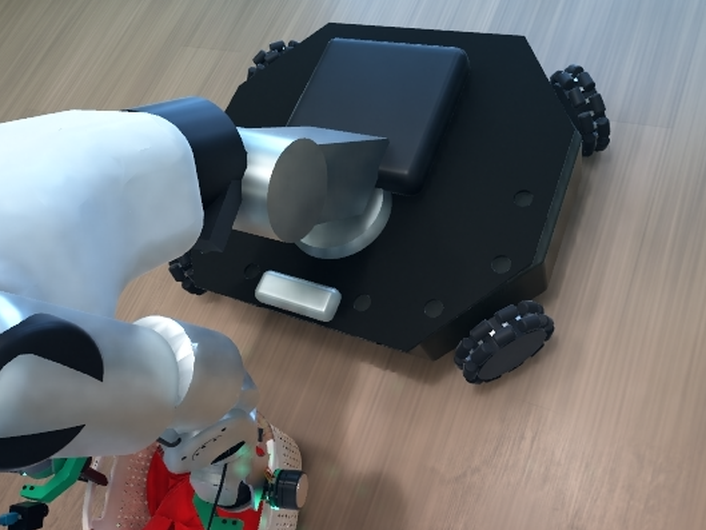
[request] Can you tell if the surface at [406, 373] is closer to the camera than the surface at [690, 354]? (yes/no)
[reply] No.
[request] What depth would a depth sensor at the camera report for the surface at [122, 478], in meters?
[reply] About 0.92m.
[request] Is the surface at [332, 393] less than 0.7m away from where the picture was taken? (yes/no)
[reply] No.
[request] The surface at [659, 10] and the surface at [491, 186]: which of them is farther from the lens?
[reply] The surface at [659, 10].
